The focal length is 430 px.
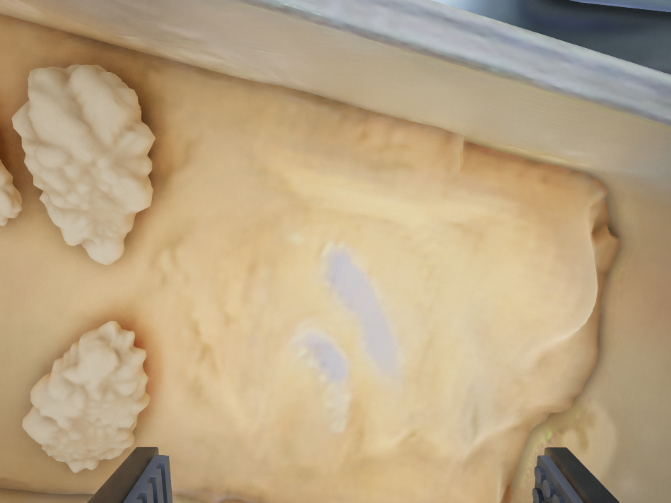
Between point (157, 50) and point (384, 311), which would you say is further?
point (384, 311)

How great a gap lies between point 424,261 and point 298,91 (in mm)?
134

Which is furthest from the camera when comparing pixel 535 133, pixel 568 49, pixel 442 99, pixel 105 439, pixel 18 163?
pixel 105 439

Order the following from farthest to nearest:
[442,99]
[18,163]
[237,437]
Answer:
[237,437] > [18,163] > [442,99]

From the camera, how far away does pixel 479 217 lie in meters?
0.252

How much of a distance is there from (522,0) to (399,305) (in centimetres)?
19.9

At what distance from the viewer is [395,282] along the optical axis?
0.286m

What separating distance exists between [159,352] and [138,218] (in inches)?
3.38

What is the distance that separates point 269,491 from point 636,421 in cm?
23.8

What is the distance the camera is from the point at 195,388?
0.278m

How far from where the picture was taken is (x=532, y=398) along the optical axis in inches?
11.42

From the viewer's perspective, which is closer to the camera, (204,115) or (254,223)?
(204,115)

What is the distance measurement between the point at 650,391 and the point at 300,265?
212 millimetres

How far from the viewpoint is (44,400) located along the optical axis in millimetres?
232

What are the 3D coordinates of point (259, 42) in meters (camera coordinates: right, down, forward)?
(-0.026, -0.071, 0.145)

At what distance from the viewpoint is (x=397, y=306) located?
0.957 feet

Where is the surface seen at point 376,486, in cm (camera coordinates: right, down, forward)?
(3.0, 17.4, 31.5)

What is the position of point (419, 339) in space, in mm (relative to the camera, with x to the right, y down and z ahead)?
(60, 62, 300)

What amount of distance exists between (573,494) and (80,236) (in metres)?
0.225

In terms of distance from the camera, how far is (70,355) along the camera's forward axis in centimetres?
23.7

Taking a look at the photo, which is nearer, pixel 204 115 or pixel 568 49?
pixel 568 49

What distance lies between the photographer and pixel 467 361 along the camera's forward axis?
28.3cm

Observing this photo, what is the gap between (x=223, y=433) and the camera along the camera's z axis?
0.284 m
